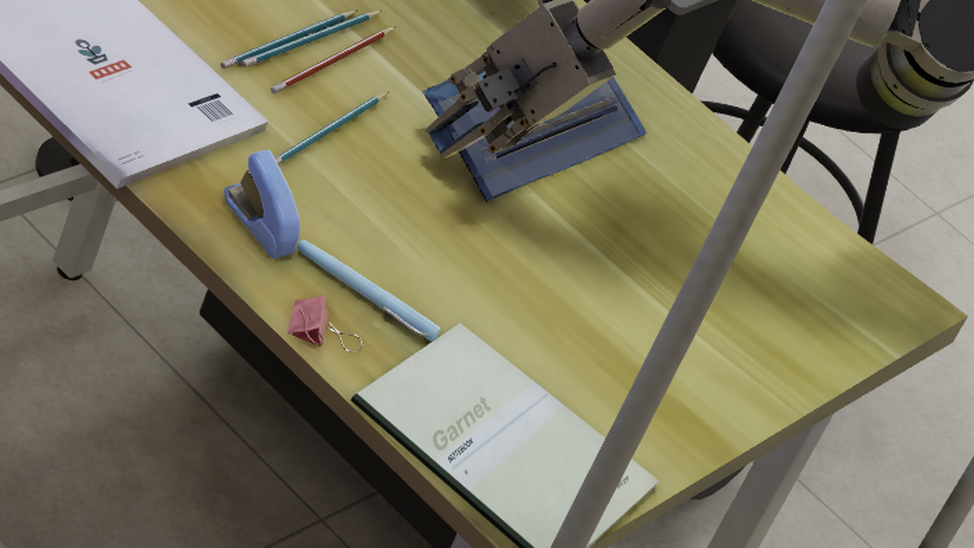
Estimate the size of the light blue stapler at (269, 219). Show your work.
Physical span ≈ 8.3 cm
Endpoints: (245, 170), (287, 255)
Span in the image = √((287 − 245)² + (255 − 170)²) = 95 px
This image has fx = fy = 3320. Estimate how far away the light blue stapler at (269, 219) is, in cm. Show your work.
Depth = focal length × physical span / span in the image = 3320 × 8.3 / 95 = 290.1 cm
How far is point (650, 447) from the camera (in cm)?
281.4
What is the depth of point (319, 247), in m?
2.893
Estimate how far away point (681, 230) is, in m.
3.061
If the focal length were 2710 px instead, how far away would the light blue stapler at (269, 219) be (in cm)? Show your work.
Depth = focal length × physical span / span in the image = 2710 × 8.3 / 95 = 236.8 cm
